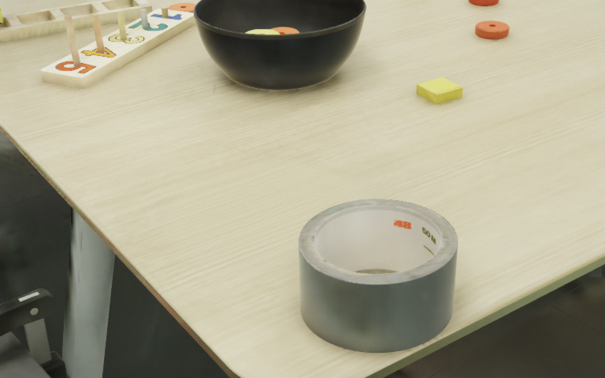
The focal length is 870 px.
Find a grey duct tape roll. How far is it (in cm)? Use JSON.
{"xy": [421, 278], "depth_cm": 48.3}
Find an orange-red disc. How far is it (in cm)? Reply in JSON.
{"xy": [490, 27], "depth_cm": 96.1}
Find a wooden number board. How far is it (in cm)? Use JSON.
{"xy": [128, 48], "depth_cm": 92.2}
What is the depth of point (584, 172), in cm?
68.6
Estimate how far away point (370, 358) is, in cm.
49.8
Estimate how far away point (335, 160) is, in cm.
71.4
